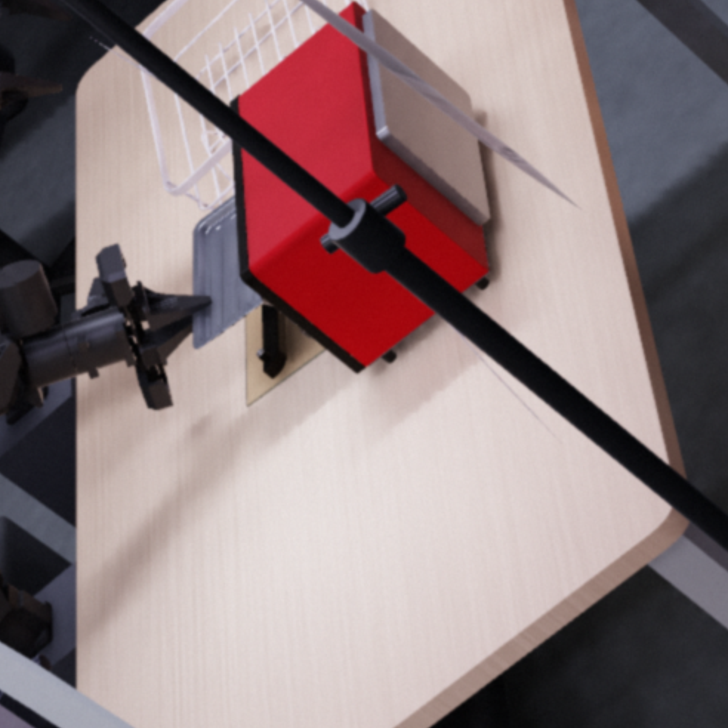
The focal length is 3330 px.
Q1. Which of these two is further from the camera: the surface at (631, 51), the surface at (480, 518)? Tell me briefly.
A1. Looks like the surface at (631, 51).

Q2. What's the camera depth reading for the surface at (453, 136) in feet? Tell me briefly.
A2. The depth is 11.2 ft.

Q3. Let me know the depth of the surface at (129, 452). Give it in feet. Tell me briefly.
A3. The surface at (129, 452) sits about 12.1 ft away.

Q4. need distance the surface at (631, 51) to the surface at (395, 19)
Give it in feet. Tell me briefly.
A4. ~3.9 ft

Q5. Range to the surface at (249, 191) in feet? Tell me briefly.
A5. Close to 11.1 ft.

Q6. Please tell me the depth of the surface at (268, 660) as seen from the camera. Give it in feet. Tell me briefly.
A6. About 10.6 ft from the camera.

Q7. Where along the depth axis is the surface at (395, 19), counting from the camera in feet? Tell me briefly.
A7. About 12.6 ft from the camera.

